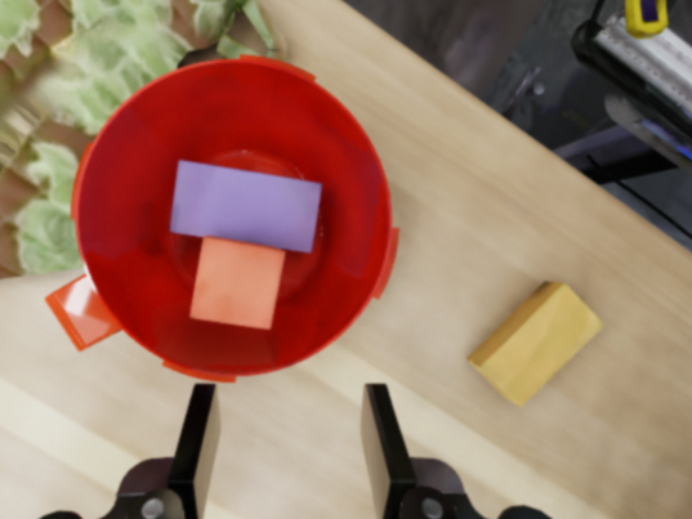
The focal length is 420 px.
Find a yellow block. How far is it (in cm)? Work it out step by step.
Pixel: (503, 361)
Edge pixels: (492, 385), (579, 298)
Size in pixels = √((579 − 492)² + (385 − 298)²) = 123 px
Actual size ≈ 7.5 cm
Depth = focal length × actual size ÷ size in pixels = 420 × 7.5 ÷ 123 = 25.6 cm
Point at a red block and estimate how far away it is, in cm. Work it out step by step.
Pixel: (226, 294)
Edge pixels: (196, 276), (278, 290)
Size in pixels = √((278 − 196)² + (290 − 276)²) = 83 px
Actual size ≈ 3.6 cm
Depth = focal length × actual size ÷ size in pixels = 420 × 3.6 ÷ 83 = 18.2 cm
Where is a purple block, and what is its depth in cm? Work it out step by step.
Pixel: (231, 193)
Edge pixels: (173, 195), (316, 217)
Size in pixels = √((316 − 173)² + (217 − 195)²) = 145 px
Actual size ≈ 7.5 cm
Depth = focal length × actual size ÷ size in pixels = 420 × 7.5 ÷ 145 = 21.7 cm
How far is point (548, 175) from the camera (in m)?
0.272
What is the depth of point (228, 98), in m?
0.211
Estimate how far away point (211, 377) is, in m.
0.194
